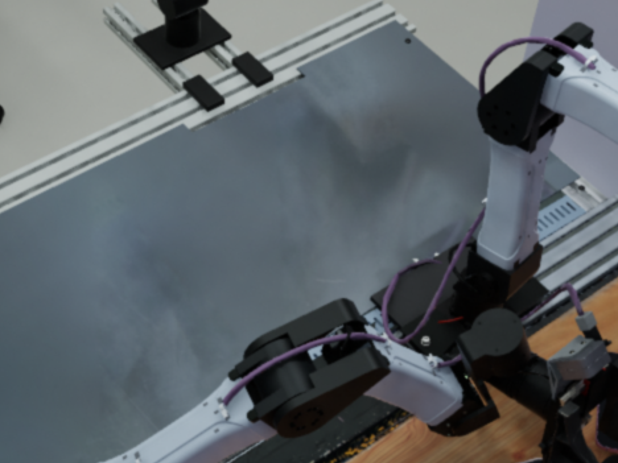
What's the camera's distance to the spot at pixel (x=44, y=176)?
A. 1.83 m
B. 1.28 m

A

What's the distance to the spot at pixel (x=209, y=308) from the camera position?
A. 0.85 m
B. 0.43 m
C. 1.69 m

C

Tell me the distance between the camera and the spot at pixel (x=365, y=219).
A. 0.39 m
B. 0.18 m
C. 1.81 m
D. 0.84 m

C

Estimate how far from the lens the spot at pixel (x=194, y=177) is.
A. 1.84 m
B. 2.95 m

A

